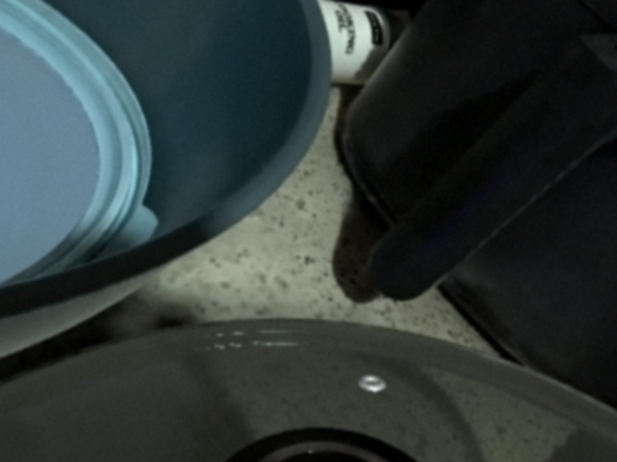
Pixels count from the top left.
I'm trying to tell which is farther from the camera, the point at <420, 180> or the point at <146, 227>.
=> point at <420, 180>
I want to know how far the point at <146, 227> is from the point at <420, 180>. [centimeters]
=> 17.2
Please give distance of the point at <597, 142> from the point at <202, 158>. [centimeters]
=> 14.9
